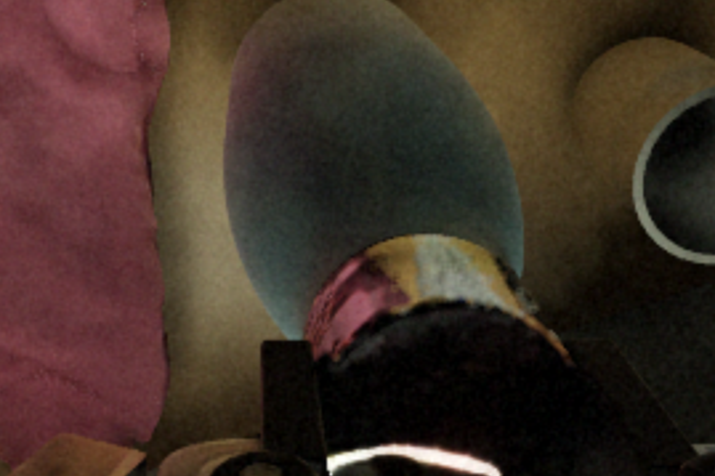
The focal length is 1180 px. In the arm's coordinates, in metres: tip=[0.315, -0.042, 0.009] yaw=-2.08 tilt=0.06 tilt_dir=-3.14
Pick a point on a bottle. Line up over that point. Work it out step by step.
Bottle: pixel (365, 171)
Going straight down, the gripper lands at: (415, 345)
Error right in the image ≈ -0.005 m
Error up in the image ≈ 0.019 m
Image right, in the arm's axes = (cos(yaw), sin(yaw)) = (cos(-2.08), sin(-2.08)) = (-0.487, -0.873)
Image up, in the arm's axes = (-sin(yaw), cos(yaw)) = (0.873, -0.487)
Move = error right · image right + error up · image up = -0.005 · (-0.487, -0.873) + 0.019 · (0.873, -0.487) = (0.019, -0.005) m
Target = tip + move = (0.315, -0.042) + (0.019, -0.005) = (0.334, -0.047) m
Length of the move = √(0.019² + (-0.005)²) = 0.01965 m
Lined up before the move (within 0.02 m)? 0.01965 < 0.02, so yes
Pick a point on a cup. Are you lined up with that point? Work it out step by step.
Cup: pixel (647, 128)
Going straight down, the gripper lands at: (415, 345)
Error right in the image ≈ 0.098 m
Error up in the image ≈ -0.014 m, ignoring height (the point only appears above the landing spot because of the viewpoint)
Image right, in the arm's axes = (cos(yaw), sin(yaw)) = (cos(-2.08), sin(-2.08)) = (-0.487, -0.873)
Image up, in the arm's axes = (-sin(yaw), cos(yaw)) = (0.873, -0.487)
Move = error right · image right + error up · image up = 0.098 · (-0.487, -0.873) + (-0.014) · (0.873, -0.487) = (-0.060, -0.079) m
Target = tip + move = (0.315, -0.042) + (-0.060, -0.079) = (0.255, -0.121) m
Length of the move = √((-0.060)² + (-0.079)²) = 0.099 m
Lined up (within 0.02 m)? 0.099 ≥ 0.02, so no
